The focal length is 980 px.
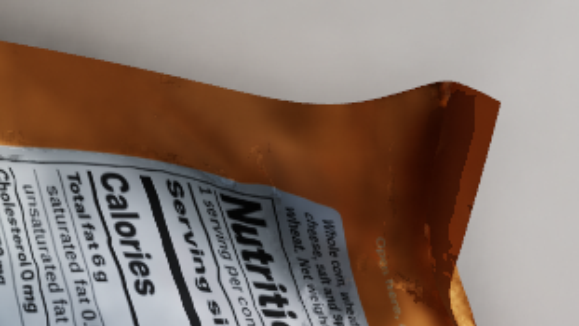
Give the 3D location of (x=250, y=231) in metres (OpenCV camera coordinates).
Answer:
(-0.005, 0.008, 0.121)

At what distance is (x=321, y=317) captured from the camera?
12.4 cm

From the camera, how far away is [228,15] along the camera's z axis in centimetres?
14.0

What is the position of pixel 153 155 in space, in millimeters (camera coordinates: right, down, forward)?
(-17, -1, 121)

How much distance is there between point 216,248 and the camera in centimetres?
12.0

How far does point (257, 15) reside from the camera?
0.462 feet

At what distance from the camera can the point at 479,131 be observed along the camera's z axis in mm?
102

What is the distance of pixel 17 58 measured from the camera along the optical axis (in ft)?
0.38

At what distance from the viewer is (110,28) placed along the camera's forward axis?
0.446ft

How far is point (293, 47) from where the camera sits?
14.3cm

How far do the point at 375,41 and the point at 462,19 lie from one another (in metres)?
0.01

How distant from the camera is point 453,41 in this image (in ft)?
0.49

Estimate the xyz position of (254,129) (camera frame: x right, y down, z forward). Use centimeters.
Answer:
(-0.4, -0.4, 11.3)

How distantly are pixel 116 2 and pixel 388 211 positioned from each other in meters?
0.05

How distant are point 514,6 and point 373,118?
0.05 meters
